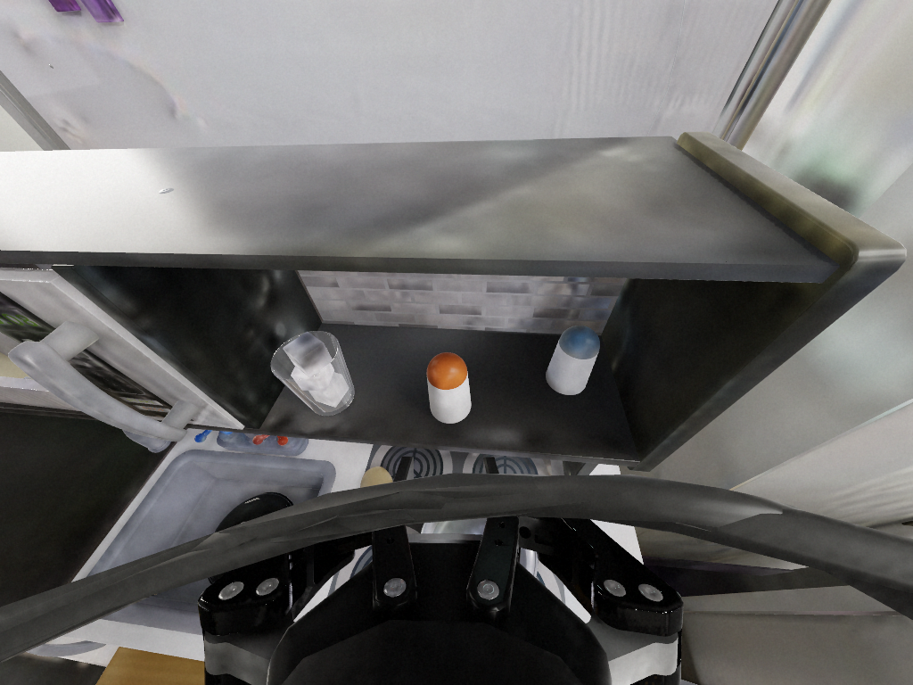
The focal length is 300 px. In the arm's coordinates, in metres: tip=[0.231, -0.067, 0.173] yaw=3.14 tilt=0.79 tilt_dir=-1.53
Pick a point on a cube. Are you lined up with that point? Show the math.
Cube: at (309, 352)
Going straight down, the gripper lands at: (461, 540)
Gap right in the picture ≈ -0.096 m
Gap up in the picture ≈ 0.069 m
Picture right, in the arm's axes = (cos(yaw), sin(yaw)) = (cos(3.14), sin(3.14)) = (-1.000, 0.002)
Picture up, in the arm's axes = (-sin(yaw), cos(yaw)) = (-0.002, -1.000)
Move = gap right × picture right + gap up × picture up = -0.096 × (-1.000, 0.002) + 0.069 × (-0.002, -1.000) = (0.096, -0.069) m
New position = tip + move = (0.231, -0.067) + (0.096, -0.069) = (0.327, -0.136) m
Distance to move = √(0.096² + (-0.069)²) = 0.118 m
Lined up (within 0.02 m)? 0.118 ≥ 0.02, so no
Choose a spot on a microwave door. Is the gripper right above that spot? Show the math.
Microwave door: at (95, 374)
Going straight down, the gripper lands at: (461, 540)
Gap right in the picture ≈ -0.234 m
Gap up in the picture ≈ 0.053 m
Picture right, in the arm's axes = (cos(yaw), sin(yaw)) = (cos(3.14), sin(3.14)) = (-1.000, 0.002)
Picture up, in the arm's axes = (-sin(yaw), cos(yaw)) = (-0.002, -1.000)
Move = gap right × picture right + gap up × picture up = -0.234 × (-1.000, 0.002) + 0.053 × (-0.002, -1.000) = (0.234, -0.053) m
New position = tip + move = (0.231, -0.067) + (0.234, -0.053) = (0.465, -0.120) m
Distance to move = √(0.234² + (-0.053)²) = 0.240 m
Lined up (within 0.02 m)? 0.240 ≥ 0.02, so no
